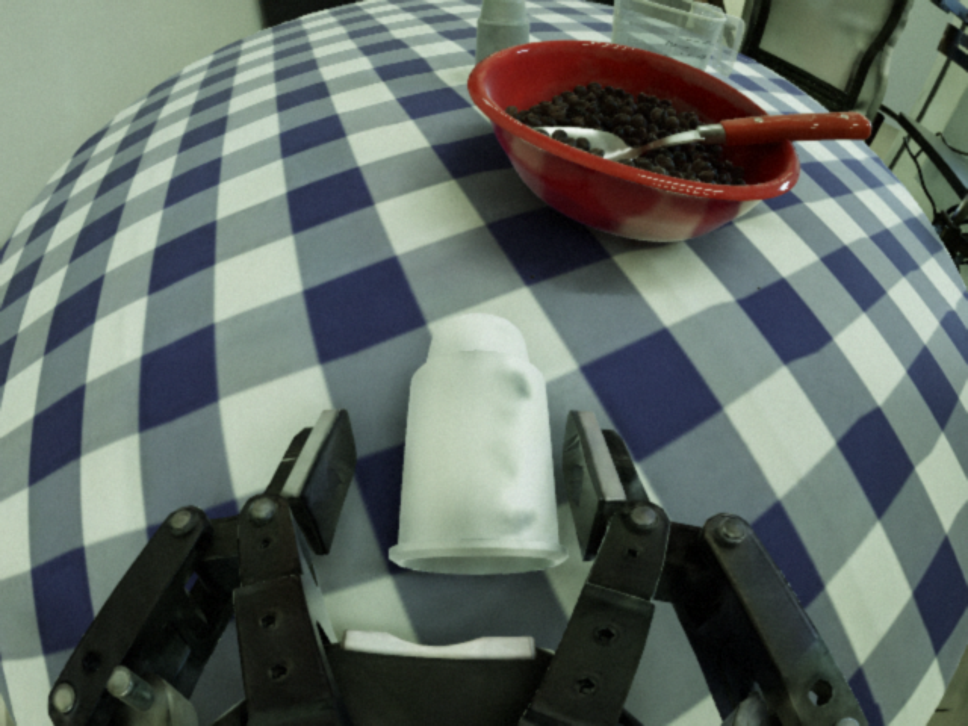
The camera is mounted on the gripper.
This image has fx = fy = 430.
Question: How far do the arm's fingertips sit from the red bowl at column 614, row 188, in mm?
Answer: Approximately 97mm

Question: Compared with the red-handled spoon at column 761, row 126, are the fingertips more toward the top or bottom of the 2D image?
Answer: Bottom

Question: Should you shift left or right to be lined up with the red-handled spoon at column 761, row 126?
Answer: Right

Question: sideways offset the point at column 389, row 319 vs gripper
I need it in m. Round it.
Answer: 0.03m left

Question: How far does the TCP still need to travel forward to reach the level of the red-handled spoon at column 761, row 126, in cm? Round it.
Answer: Approximately 9cm

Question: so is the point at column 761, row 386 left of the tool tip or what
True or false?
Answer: False

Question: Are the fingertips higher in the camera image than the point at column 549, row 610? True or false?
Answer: True

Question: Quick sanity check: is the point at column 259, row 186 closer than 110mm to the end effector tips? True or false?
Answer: False

